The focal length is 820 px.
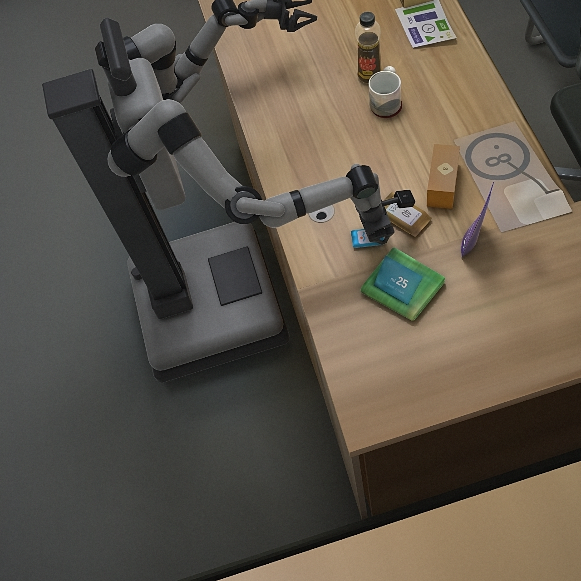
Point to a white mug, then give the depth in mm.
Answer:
(382,94), 2275 mm

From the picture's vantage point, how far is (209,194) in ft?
6.243

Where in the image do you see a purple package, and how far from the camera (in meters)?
(475, 230), 2.018 meters

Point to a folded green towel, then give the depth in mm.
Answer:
(431, 282), 2051 mm

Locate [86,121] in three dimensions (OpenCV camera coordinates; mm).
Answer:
(-493, -408, 1975)

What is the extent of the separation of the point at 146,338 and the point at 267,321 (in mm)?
416

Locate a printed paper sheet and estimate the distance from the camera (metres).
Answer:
[427, 17], 2.522 metres

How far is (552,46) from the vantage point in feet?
9.718

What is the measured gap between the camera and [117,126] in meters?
2.080

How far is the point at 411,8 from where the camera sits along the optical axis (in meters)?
2.547

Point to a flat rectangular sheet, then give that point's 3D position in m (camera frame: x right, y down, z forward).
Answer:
[530,201], at (0.632, -0.234, 2.158)

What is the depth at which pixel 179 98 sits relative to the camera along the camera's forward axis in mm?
2367

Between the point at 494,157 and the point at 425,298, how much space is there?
49.0 cm

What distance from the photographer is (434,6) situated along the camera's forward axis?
2.539 meters

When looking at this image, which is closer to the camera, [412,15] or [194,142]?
[194,142]

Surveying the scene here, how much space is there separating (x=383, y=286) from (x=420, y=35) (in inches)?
34.94

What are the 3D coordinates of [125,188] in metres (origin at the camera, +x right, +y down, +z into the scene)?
(-0.449, -0.278, 2.221)

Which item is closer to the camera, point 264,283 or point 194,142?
point 194,142

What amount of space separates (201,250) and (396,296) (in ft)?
3.492

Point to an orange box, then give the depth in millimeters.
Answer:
[450, 155], 2171 millimeters

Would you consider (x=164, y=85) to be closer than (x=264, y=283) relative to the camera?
Yes

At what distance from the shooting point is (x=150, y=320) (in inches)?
110.59

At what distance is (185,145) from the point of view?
1861mm
